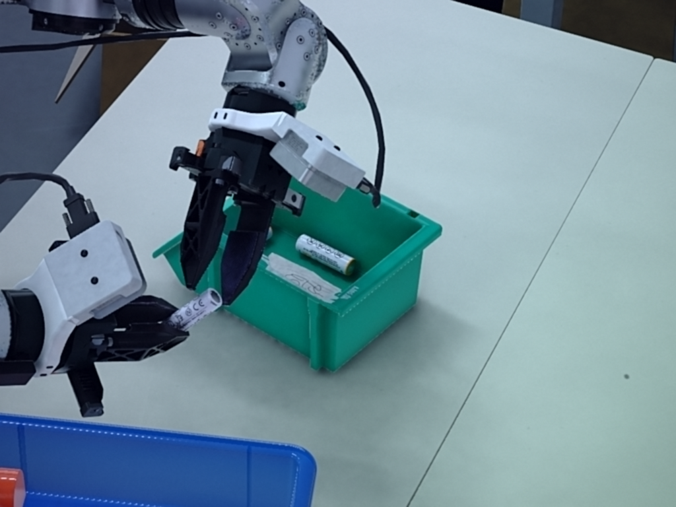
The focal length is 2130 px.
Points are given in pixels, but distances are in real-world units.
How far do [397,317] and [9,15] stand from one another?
178.6 cm

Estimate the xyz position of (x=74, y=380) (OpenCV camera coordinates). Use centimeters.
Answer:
(-16.9, 8.2, 136.8)

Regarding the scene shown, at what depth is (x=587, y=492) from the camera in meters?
1.477

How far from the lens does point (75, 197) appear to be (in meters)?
1.340

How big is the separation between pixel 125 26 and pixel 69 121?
0.169 metres

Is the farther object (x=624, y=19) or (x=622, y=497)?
(x=624, y=19)

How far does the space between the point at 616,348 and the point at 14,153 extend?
1.571 meters

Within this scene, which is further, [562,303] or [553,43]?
[553,43]

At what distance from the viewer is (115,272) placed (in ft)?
4.279

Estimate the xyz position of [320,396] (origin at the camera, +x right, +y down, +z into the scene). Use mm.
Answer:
(-13, 104, 1544)

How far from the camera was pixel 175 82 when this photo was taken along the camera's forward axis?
6.003 feet

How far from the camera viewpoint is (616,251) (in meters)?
1.672

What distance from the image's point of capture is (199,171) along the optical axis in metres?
1.412

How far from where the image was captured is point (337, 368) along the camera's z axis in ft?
5.119

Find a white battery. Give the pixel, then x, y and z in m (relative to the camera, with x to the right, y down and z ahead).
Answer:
[211, 297], at (-0.083, 0.029, 1.403)

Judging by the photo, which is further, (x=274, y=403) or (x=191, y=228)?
(x=274, y=403)

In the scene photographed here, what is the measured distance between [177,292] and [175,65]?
295mm

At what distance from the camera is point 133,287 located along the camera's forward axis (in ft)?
4.280
